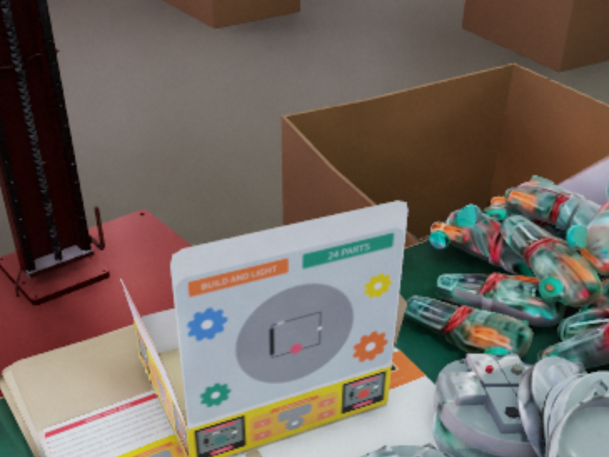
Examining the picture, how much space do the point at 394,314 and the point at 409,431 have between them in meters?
0.104

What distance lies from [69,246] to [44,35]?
1.469ft

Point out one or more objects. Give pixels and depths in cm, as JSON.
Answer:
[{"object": "printed cardboard box", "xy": [229, 364], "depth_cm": 56.3}]

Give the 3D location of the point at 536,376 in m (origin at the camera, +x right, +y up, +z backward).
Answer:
(0.179, -0.114, -0.599)

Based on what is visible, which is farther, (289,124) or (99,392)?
(289,124)

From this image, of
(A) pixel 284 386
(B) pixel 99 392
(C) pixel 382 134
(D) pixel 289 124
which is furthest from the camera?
(C) pixel 382 134

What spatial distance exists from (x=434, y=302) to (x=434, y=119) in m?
1.005

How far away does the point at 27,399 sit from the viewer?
0.669 metres

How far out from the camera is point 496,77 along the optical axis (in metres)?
1.753

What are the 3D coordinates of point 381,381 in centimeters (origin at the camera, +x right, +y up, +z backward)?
(6.3, -12.6, -64.3)

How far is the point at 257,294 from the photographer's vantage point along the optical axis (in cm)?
54.1

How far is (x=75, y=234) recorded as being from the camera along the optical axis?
1676 mm

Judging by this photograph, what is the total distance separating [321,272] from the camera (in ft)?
1.821

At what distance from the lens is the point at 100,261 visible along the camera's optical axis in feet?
5.736

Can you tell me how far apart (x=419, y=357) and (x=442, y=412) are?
12.5 centimetres

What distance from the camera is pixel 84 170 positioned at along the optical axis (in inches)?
104.00

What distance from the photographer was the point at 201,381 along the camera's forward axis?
55.9cm
